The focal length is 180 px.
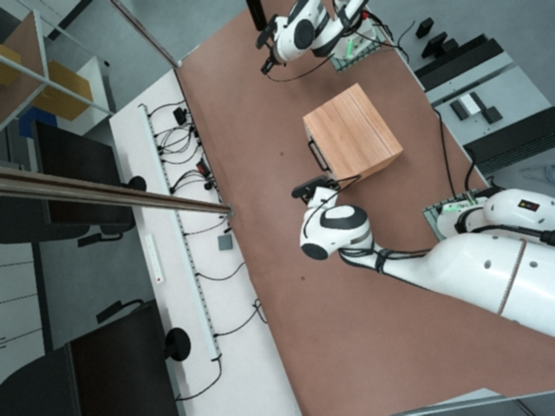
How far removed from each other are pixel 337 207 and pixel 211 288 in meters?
0.980

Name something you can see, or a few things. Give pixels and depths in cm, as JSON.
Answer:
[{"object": "wooden box", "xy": [354, 148], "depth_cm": 71.3}]

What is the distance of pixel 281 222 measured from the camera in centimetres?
98.6

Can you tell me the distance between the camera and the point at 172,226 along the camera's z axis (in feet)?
3.944

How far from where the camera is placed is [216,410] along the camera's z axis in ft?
3.305

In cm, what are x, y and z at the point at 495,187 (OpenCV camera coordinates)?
(90.5, -8.5, 72.6)

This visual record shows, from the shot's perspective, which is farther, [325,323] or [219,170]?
[219,170]

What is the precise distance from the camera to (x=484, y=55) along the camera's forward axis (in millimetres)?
1086

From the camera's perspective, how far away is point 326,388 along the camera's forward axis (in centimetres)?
85.5

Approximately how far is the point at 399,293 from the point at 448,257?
68.8 cm

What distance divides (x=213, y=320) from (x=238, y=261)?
39.0cm

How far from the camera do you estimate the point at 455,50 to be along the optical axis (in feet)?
3.792

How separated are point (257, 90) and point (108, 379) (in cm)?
163.7

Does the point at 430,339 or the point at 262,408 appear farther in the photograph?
the point at 262,408

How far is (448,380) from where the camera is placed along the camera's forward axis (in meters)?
0.732

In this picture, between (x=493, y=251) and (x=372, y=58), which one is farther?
(x=372, y=58)

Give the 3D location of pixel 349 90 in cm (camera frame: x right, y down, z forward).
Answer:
(30.1, -49.5, 73.7)

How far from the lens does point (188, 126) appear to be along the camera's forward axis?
4.046 ft
